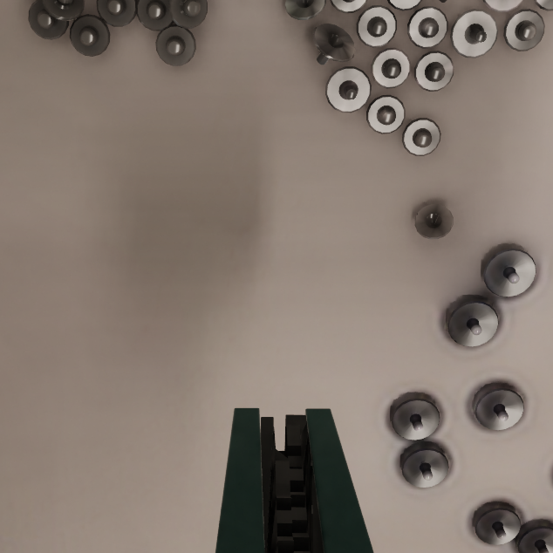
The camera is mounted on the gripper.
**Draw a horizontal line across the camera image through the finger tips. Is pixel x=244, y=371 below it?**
No.

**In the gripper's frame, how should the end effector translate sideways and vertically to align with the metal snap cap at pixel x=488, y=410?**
The sideways and vertical offset from the gripper's axis to the metal snap cap at pixel x=488, y=410 is 55 mm right and 27 mm down.

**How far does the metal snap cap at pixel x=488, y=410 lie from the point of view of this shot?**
In camera coordinates, the metal snap cap at pixel x=488, y=410 has a depth of 203 mm.

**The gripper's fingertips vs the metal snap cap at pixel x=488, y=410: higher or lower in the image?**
In the image, the gripper's fingertips appear lower than the metal snap cap at pixel x=488, y=410.

